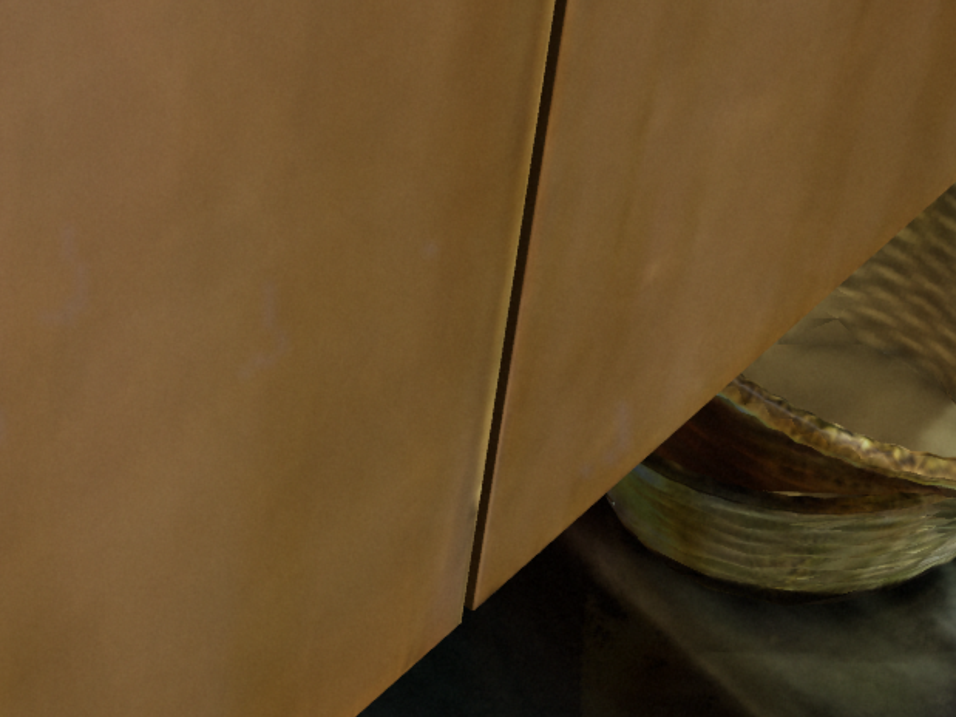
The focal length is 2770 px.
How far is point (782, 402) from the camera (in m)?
0.817
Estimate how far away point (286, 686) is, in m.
0.575
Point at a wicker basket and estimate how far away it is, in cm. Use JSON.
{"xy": [720, 521], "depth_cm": 85.3}
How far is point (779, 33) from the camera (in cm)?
59.7
